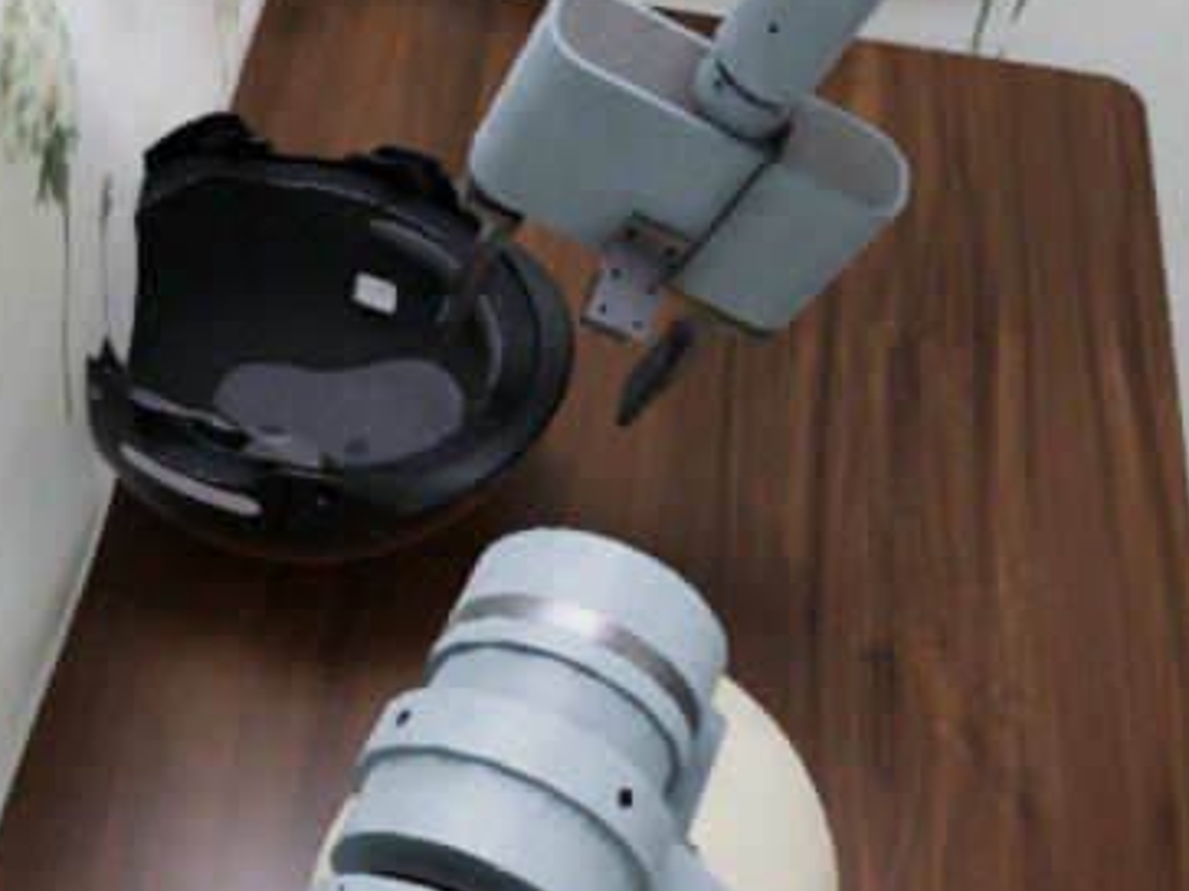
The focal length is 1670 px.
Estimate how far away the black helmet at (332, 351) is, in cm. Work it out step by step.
Actual size ≈ 22.5 cm
Edges: (273, 559), (392, 144)
Size in pixels = √((392 - 273)² + (559 - 144)²) = 432 px
Distance = focal length · actual size / size in pixels = 1670 · 22.5 / 432 = 87.0 cm
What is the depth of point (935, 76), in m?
1.11
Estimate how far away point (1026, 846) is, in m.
0.81
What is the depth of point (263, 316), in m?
0.90
